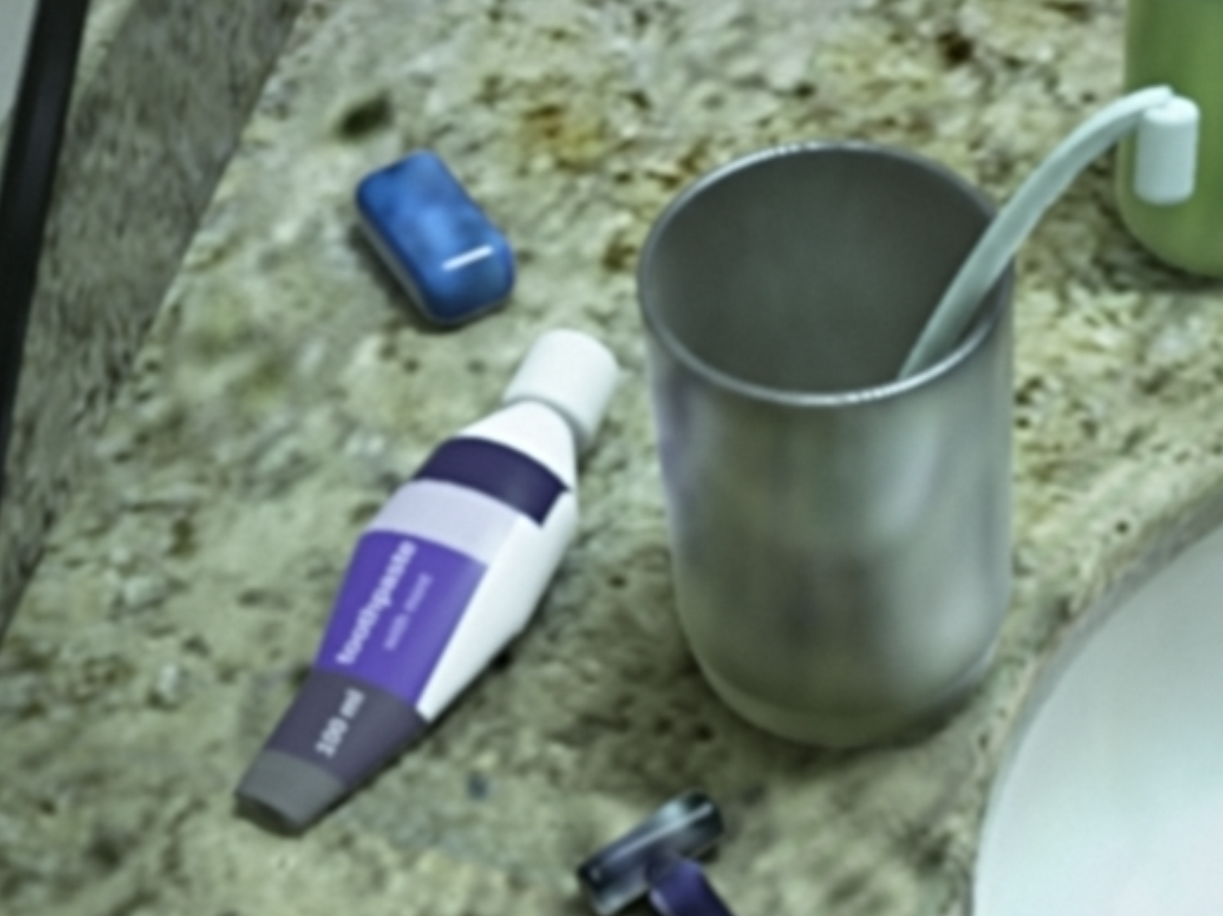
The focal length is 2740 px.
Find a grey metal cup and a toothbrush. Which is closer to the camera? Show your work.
Grey metal cup: at (832, 607), depth ≈ 55.5 cm
Toothbrush: at (1176, 116), depth ≈ 47.2 cm
Comparison: 47.2 < 55.5
Closer: toothbrush
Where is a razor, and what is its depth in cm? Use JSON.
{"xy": [674, 836], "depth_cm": 56.9}
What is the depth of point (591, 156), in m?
0.729
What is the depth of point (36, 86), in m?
0.439
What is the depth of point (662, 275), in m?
0.548
